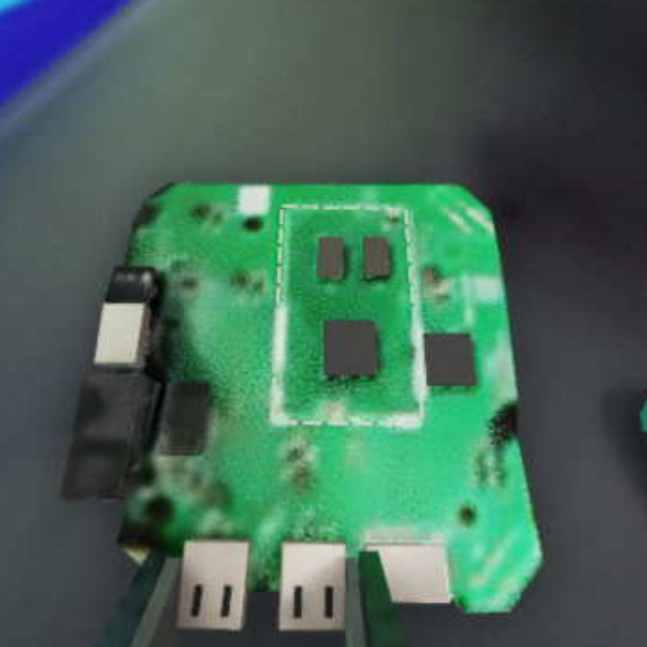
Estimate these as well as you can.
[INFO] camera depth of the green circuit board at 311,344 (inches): 5.5
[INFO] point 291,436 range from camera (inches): 5.3
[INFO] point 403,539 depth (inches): 5.1
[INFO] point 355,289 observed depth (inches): 5.6
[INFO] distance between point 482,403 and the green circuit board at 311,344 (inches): 1.7
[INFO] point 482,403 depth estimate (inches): 5.4
